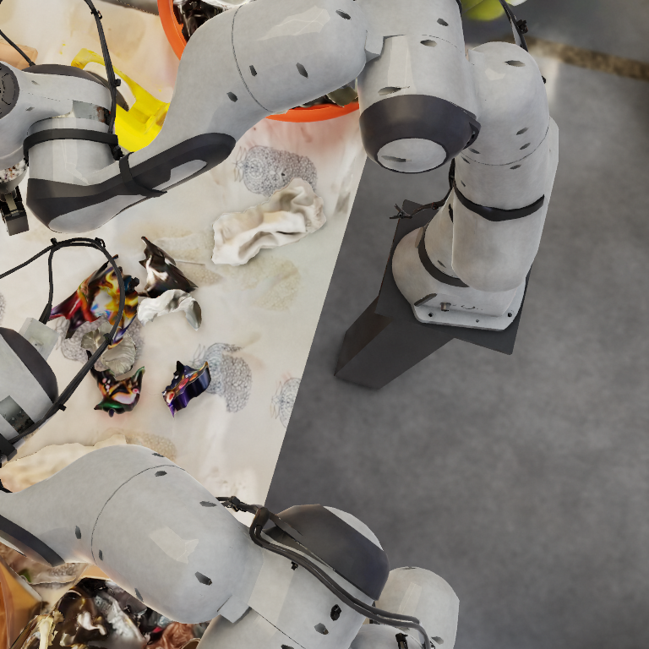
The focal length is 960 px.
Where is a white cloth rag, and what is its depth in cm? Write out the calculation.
Position in the image: (248, 229)
Edge pixels: (212, 252), (319, 196)
Size in the image = √((319 - 212)² + (252 - 196)²) = 121 px
True size ≈ 19.7 cm
Distance = focal length × true size / size in the image = 960 × 19.7 / 121 = 156.3 cm
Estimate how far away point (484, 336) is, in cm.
155.9
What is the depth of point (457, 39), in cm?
94.8
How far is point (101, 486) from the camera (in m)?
0.81
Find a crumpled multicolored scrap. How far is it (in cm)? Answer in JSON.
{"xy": [126, 397], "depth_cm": 142.5}
